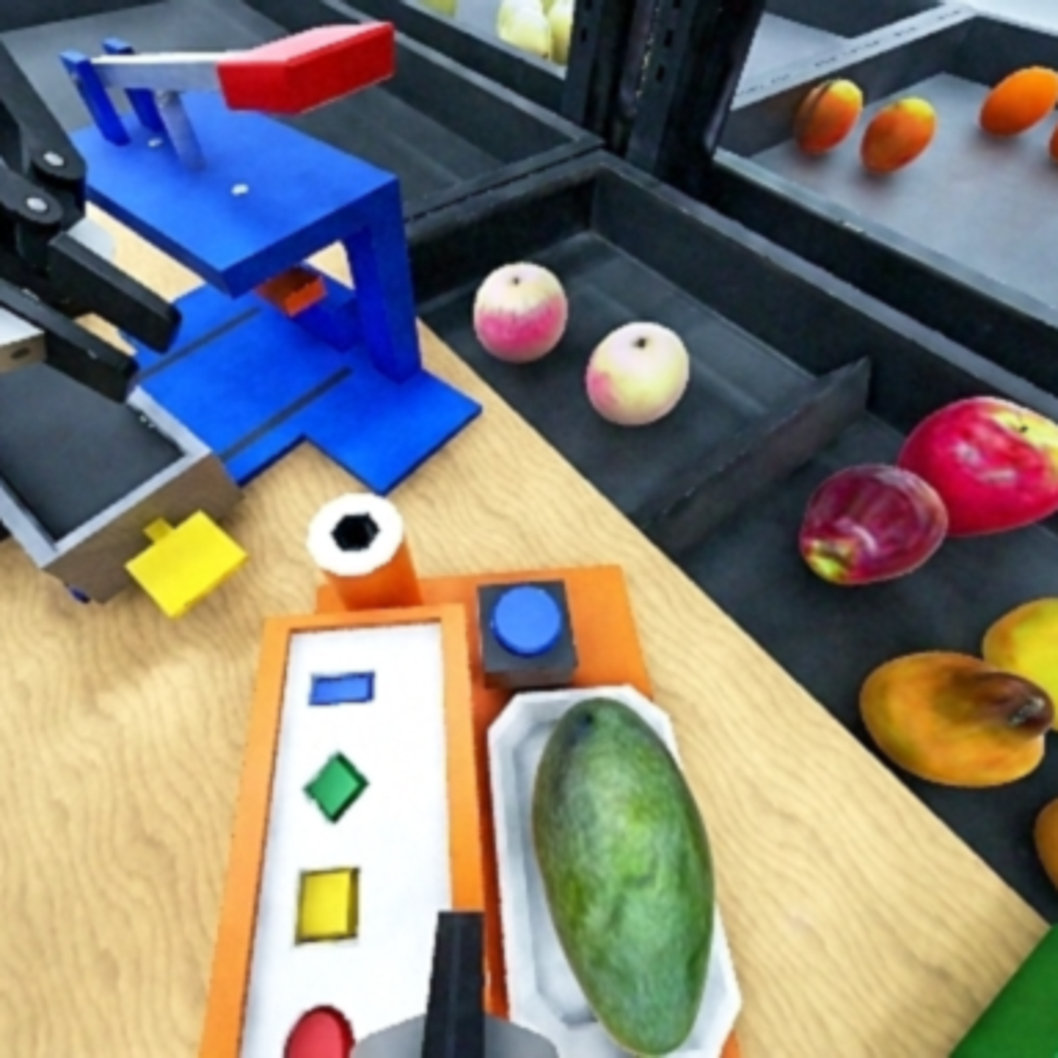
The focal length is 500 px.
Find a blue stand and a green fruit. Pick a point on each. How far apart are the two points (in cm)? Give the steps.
Blue stand: at (340, 395), depth ≈ 32.6 cm
Green fruit: at (607, 921), depth ≈ 14.7 cm
Offset across the image ≈ 24.0 cm
Depth offset = 32.6 - 14.7 = 17.9 cm
Total distance = √(offset across the image² + depth offset²) = √(24.0² + 17.9²) = 29.9 cm
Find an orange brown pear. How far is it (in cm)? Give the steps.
Position in the image: (940, 701)
Edge pixels: (932, 782), (973, 658)
Size in pixels = √((973 - 932)² + (782 - 658)²) = 131 px
Physical size ≈ 7.2 cm
Distance from the camera = focal length · physical size / size in pixels = 500 · 7.2 / 131 = 27.5 cm
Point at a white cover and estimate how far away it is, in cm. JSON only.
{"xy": [340, 976], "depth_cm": 14.1}
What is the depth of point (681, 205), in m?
0.499
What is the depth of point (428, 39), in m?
0.820
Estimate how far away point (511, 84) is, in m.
0.734
